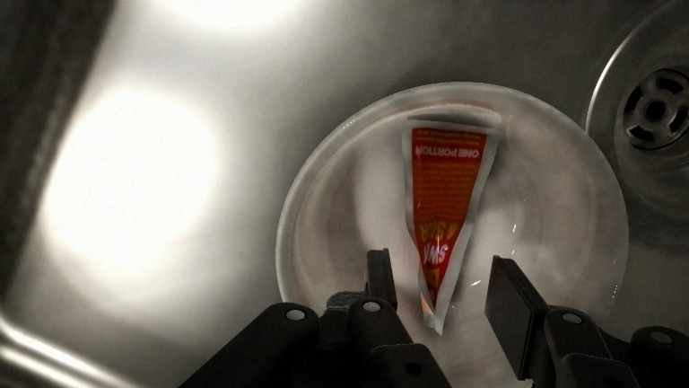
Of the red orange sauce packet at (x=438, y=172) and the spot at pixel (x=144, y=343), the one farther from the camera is the spot at pixel (x=144, y=343).
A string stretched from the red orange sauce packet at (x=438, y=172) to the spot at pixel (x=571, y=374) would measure 10.6 centimeters.
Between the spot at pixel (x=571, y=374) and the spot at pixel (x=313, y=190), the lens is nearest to the spot at pixel (x=571, y=374).
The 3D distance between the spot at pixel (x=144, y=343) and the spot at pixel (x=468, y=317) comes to 15.2 centimeters.
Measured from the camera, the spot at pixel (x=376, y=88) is 19.6 centimeters away.
